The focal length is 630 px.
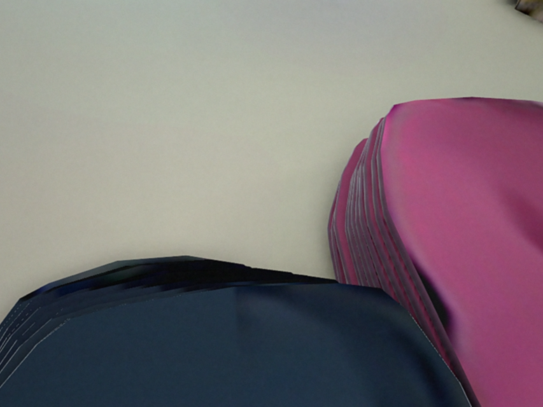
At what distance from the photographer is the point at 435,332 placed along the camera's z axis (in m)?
0.121

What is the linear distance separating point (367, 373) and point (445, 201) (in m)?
0.052

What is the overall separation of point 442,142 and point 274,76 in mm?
100

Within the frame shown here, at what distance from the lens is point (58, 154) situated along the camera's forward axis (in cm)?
20.0

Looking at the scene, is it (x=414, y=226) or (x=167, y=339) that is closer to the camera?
(x=167, y=339)

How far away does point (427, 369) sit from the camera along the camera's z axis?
104mm

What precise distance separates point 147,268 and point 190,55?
0.384 feet

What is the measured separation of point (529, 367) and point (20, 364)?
0.088 m

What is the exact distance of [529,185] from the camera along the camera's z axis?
0.145 m

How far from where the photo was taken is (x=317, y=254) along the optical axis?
0.593ft

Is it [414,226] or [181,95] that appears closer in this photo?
[414,226]

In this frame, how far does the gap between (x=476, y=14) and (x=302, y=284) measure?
21.4 cm

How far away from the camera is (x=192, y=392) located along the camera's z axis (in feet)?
0.320

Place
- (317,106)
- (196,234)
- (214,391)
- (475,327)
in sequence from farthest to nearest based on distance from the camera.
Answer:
1. (317,106)
2. (196,234)
3. (475,327)
4. (214,391)

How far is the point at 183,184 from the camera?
0.641 ft

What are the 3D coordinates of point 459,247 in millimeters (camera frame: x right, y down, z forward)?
(39, 9, 131)

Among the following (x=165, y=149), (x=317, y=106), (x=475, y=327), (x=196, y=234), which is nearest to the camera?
(x=475, y=327)

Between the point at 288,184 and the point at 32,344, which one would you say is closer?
the point at 32,344

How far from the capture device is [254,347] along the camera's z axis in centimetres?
10.4

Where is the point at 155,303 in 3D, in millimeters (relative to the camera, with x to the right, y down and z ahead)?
(-20, 17, 108)

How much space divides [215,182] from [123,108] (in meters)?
0.048

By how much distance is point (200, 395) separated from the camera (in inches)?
3.83

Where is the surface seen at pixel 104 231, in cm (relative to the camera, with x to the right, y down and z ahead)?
(-4.8, 0.8, 18.0)
